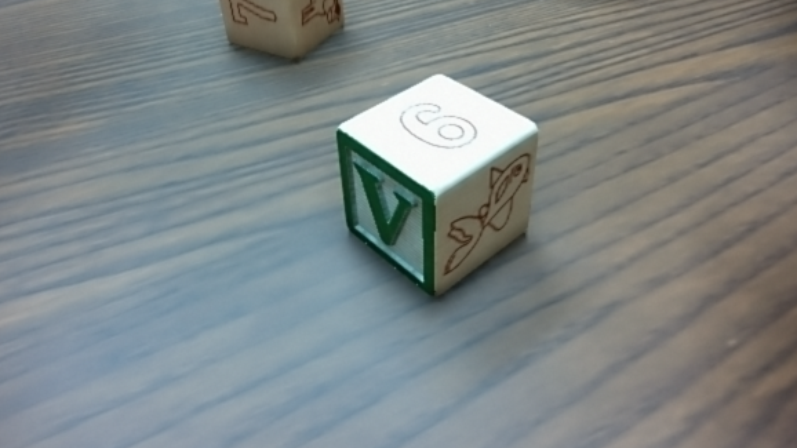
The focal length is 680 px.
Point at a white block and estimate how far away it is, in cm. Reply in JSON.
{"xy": [406, 168], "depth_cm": 12.8}
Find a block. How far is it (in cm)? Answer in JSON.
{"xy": [298, 0], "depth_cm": 21.1}
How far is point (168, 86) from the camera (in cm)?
21.2
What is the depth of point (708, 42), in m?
0.223
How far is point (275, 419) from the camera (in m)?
0.122
